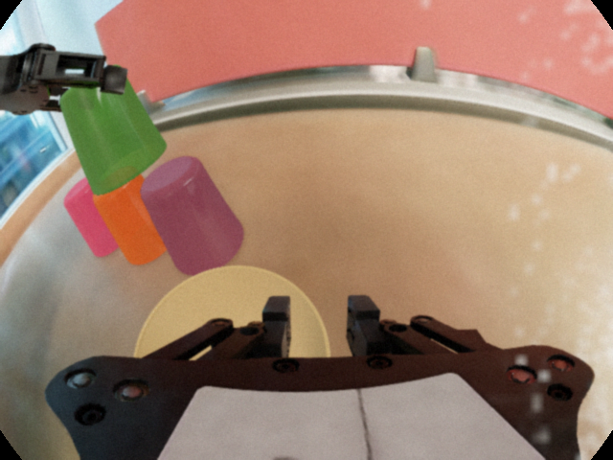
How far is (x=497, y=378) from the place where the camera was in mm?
27

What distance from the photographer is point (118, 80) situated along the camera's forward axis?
11.6 cm

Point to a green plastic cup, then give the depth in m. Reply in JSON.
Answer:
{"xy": [108, 139], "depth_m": 0.130}

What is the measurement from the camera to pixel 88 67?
0.092 metres

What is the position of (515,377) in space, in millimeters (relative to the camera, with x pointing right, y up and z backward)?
(34, -24, -25)

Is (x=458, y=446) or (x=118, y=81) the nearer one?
(x=458, y=446)

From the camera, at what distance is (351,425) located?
0.076ft

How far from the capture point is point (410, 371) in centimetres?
3.4

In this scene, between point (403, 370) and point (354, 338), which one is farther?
point (354, 338)

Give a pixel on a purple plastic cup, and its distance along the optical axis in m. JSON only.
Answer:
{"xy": [194, 234], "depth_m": 0.185}

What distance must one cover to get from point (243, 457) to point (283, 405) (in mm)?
10

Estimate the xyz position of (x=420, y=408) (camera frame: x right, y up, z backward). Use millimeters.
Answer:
(15, -23, -24)

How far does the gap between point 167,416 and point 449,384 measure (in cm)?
3.9

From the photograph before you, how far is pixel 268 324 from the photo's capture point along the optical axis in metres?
0.071

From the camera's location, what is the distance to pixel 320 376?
35mm

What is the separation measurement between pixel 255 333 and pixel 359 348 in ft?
0.101

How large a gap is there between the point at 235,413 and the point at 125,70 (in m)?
0.200

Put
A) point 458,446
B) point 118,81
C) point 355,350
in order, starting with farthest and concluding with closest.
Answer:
point 118,81 → point 355,350 → point 458,446

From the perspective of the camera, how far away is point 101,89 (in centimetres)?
10.9
